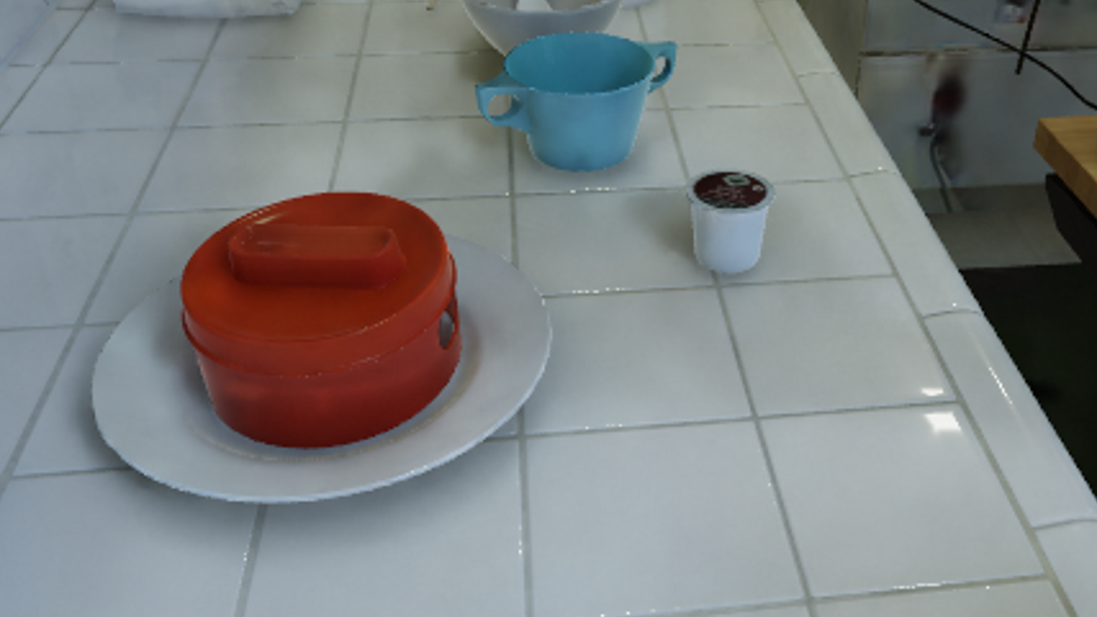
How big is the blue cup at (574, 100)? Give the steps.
True size ≈ 10.7 cm
Edges: (475, 89), (644, 109)
Size in pixels = √((644 − 475)² + (109 − 89)²) = 170 px
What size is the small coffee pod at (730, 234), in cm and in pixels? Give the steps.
True size ≈ 5.9 cm
Edges: (730, 169), (730, 271)
Size in pixels = 271 − 169 = 102 px
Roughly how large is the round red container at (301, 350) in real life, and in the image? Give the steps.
True size ≈ 11.4 cm
Edges: (198, 356), (457, 282)
Size in pixels = √((457 − 198)² + (356 − 282)²) = 269 px
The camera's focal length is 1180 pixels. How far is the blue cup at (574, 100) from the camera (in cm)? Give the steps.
Depth = focal length × true size ÷ size in pixels = 1180 × 10.7 ÷ 170 = 74.3 cm
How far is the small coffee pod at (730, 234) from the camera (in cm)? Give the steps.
Depth = focal length × true size ÷ size in pixels = 1180 × 5.9 ÷ 102 = 68.3 cm
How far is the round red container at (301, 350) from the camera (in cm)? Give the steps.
Depth = focal length × true size ÷ size in pixels = 1180 × 11.4 ÷ 269 = 50.0 cm
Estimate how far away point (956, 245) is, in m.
2.449
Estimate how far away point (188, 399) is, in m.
0.551
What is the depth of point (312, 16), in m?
0.968
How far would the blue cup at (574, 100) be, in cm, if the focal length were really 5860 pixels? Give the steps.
Depth = focal length × true size ÷ size in pixels = 5860 × 10.7 ÷ 170 = 368.8 cm
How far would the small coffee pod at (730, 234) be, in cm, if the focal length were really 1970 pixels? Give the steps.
Depth = focal length × true size ÷ size in pixels = 1970 × 5.9 ÷ 102 = 114.0 cm
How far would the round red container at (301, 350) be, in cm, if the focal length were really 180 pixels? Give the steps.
Depth = focal length × true size ÷ size in pixels = 180 × 11.4 ÷ 269 = 7.6 cm
